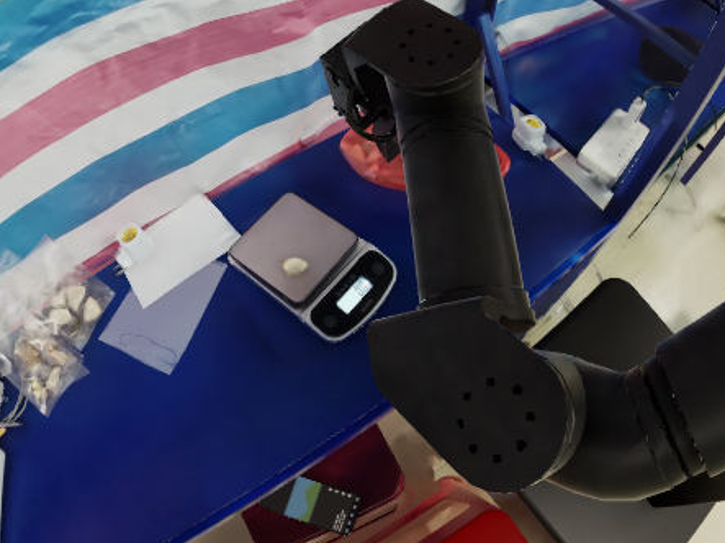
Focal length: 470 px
### Tell me how far into the scene the filled zip bag at 74,314 sits, measured from the camera.
Approximately 55.2 centimeters.

### Tell me how far into the scene the spot at pixel 594,447 sits, measured from the camera.
Approximately 21.4 centimeters.

### Tell me how far into the scene the spot at pixel 481,530 sits, measured from the camera.
Approximately 68.3 centimeters.

### Tell me how far into the scene the spot at pixel 331,329 sits, measured from the camera.
Approximately 56.2 centimeters.

### Tell me how far into the scene the spot at pixel 459,133 sits, measured from the camera.
Approximately 32.4 centimeters.

### Tell me how far into the scene the spot at pixel 675,494 sits, measured from the camera.
Approximately 71.4 centimeters.

### How far off is the spot at pixel 606,161 from whoever took this picture?
Approximately 68.8 centimeters.

